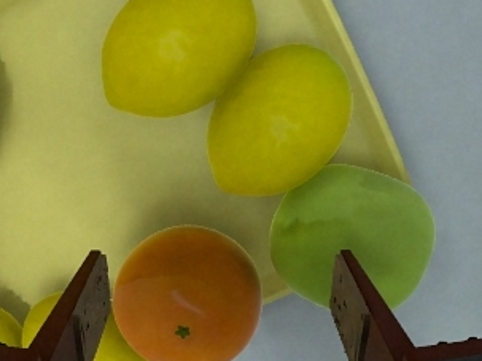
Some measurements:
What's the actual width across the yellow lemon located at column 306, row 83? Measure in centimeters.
Something like 5.4 cm.
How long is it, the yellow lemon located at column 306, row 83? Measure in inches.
close to 3.1 in
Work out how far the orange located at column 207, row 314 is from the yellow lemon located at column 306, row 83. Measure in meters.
Best guess: 0.111 m.
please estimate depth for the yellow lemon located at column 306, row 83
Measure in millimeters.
The yellow lemon located at column 306, row 83 sits about 211 mm away.
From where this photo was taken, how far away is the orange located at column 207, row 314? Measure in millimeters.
222 mm.
